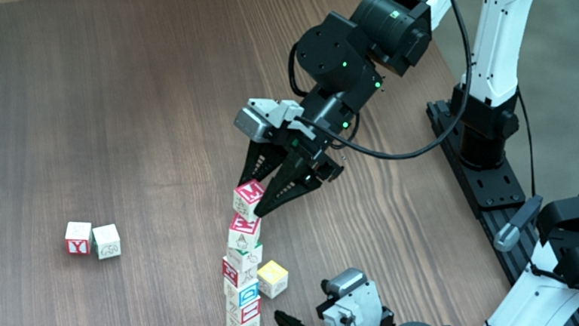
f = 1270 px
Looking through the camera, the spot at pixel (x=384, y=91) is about 2.0 m away.
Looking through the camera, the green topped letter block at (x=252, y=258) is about 1.5 m away.
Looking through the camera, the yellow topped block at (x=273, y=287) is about 1.7 m away.
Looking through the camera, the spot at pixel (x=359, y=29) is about 1.3 m away.
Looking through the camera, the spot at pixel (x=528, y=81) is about 3.2 m away.
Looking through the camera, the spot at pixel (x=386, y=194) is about 1.8 m away.
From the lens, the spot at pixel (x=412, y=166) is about 1.9 m away.
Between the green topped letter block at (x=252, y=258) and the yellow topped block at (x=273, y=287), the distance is 0.2 m.
